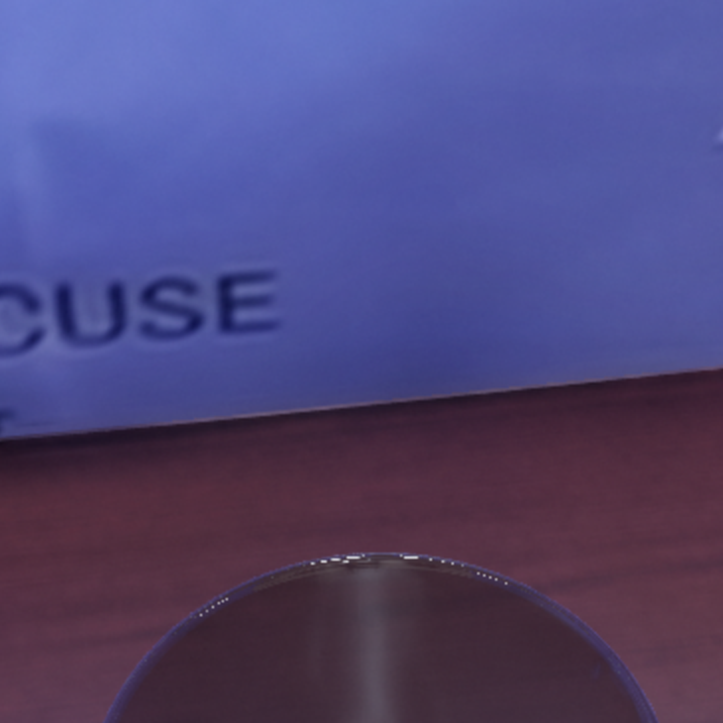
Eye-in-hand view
pixel (58, 474) camera distance	15 inches.
pixel (648, 525) camera distance	14 inches.
pixel (704, 521) camera distance	14 inches.
pixel (504, 409) camera distance	15 inches.
pixel (2, 607) camera distance	13 inches.
pixel (296, 525) camera distance	14 inches.
pixel (668, 613) observed depth	13 inches.
distance between pixel (296, 525) and pixel (504, 409)	3 inches.
